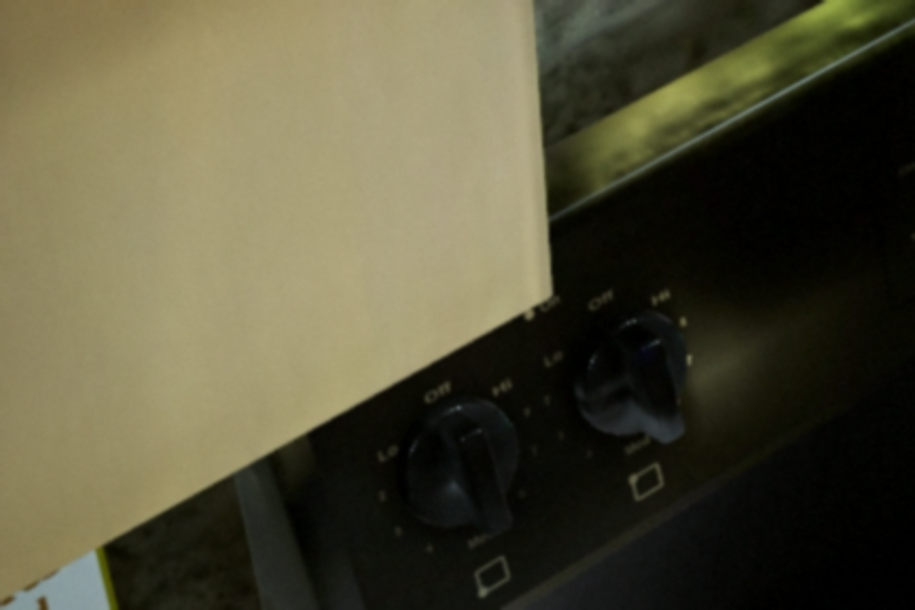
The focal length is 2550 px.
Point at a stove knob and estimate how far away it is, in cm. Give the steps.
Pixel: (632, 390)
Edges: (627, 433), (634, 309)
Size in the image = sqrt((634 - 627)**2 + (433 - 309)**2) = 124 px
Real size ~ 4.7 cm
Depth = focal length * real size / size in the image = 2550 * 4.7 / 124 = 96.7 cm
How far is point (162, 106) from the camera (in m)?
0.430
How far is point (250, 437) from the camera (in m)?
0.493
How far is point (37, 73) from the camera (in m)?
0.410
